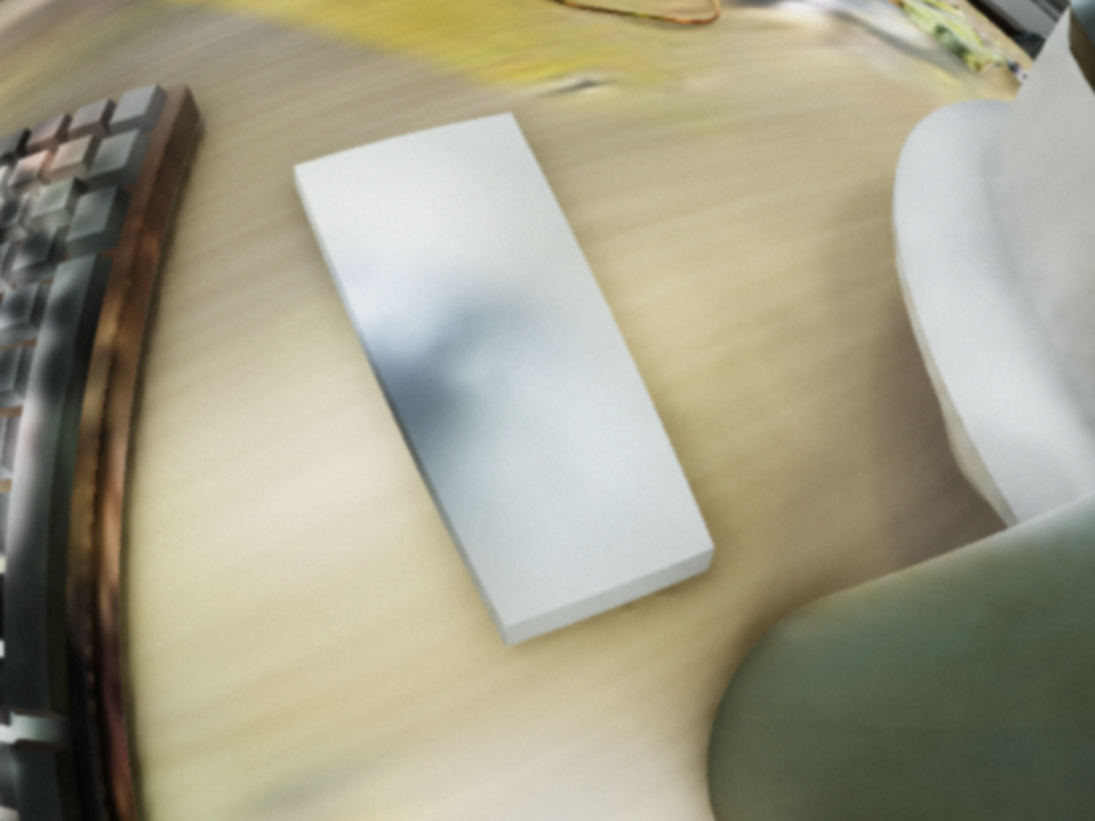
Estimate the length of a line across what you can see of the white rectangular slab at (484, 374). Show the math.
Actual size ≈ 5.5 cm
Endpoints: (393, 416), (613, 317)
Size in the image = √((613 − 393)² + (416 − 317)²) = 241 px
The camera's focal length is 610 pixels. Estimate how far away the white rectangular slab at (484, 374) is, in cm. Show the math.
Depth = focal length × actual size ÷ size in the image = 610 × 5.5 ÷ 241 = 13.9 cm
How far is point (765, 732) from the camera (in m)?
0.088
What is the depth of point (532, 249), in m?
0.145
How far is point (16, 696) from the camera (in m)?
0.083
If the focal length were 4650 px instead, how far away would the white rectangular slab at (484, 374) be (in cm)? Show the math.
Depth = focal length × actual size ÷ size in the image = 4650 × 5.5 ÷ 241 = 106.1 cm
